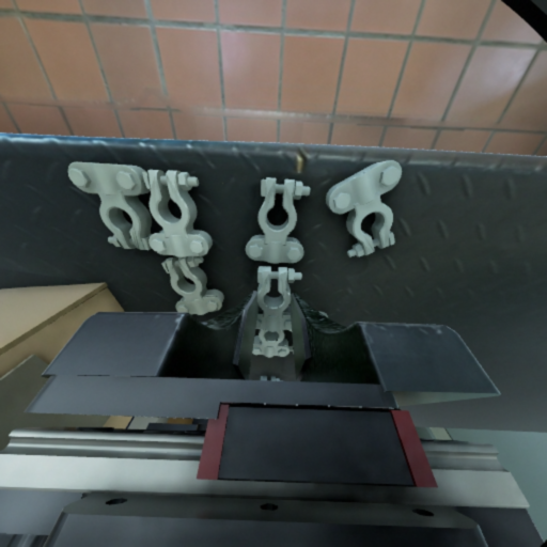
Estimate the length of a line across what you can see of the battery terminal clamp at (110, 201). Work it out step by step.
Physical size ≈ 6.2 cm
Endpoints: (110, 164), (110, 243)
Apparent size = 243 − 164 = 79 px
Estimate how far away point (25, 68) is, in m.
0.783
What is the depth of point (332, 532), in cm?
1.9
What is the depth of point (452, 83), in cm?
78.0
